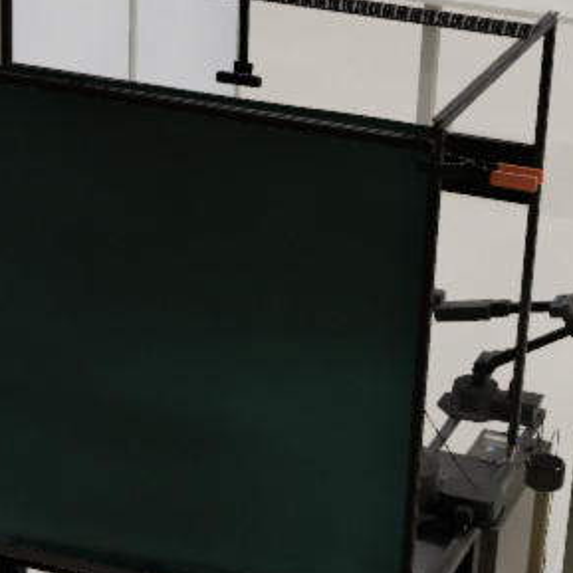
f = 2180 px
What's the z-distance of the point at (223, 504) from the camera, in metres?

Around 4.07 m

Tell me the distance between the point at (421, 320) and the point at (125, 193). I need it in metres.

Around 0.57 m

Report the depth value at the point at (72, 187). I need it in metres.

Around 3.90 m

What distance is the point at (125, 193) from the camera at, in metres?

Around 3.87 m

